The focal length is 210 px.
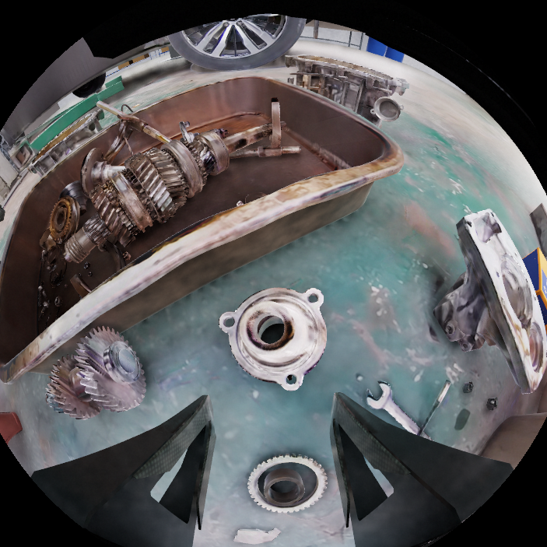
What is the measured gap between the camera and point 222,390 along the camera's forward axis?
188mm

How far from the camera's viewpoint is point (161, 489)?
0.414 feet

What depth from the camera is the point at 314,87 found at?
34.0cm

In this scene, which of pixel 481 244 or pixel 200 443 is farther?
pixel 481 244

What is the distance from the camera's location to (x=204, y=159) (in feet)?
0.813

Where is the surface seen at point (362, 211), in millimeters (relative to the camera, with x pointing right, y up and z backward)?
(132, 93, -287)

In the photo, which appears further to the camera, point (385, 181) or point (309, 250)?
point (385, 181)

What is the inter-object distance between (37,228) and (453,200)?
2.973ft

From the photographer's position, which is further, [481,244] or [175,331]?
[175,331]

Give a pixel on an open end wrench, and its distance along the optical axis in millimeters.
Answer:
(389, 407), 171 millimeters

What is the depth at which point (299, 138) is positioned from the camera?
36.1cm

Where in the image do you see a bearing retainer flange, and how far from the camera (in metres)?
[272, 364], 0.150 metres

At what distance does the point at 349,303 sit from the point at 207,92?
19.82 inches

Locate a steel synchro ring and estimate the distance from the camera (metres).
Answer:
(263, 502), 0.124 metres

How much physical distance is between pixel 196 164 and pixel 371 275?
25.6 cm

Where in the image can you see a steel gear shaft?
[174,179]

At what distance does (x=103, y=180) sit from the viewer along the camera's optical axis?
0.289 m

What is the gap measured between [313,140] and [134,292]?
14.62 inches

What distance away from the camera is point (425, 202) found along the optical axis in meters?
0.307

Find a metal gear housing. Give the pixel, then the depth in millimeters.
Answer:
(503,292), 109 millimeters

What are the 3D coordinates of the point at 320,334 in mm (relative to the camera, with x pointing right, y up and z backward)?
(38, -48, -163)

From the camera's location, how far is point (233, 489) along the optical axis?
137 mm

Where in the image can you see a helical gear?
(75, 390)
